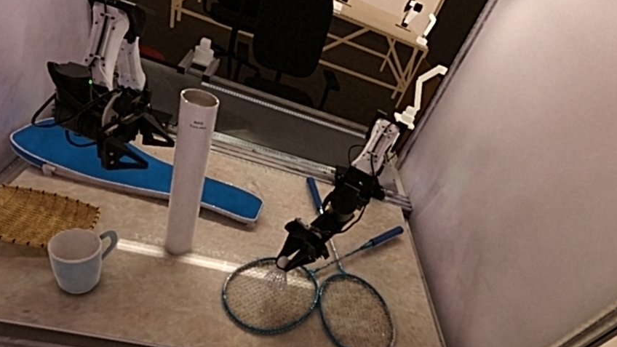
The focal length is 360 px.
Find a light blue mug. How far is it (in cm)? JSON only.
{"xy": [65, 252], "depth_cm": 71.1}
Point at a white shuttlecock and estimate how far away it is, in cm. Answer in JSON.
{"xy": [284, 260], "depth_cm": 80.3}
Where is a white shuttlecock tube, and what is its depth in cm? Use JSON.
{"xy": [190, 168], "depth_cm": 71.5}
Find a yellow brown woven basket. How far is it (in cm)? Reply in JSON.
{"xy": [44, 207], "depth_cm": 82.2}
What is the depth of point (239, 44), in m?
2.232
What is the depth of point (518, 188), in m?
0.910
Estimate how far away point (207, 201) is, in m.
0.990
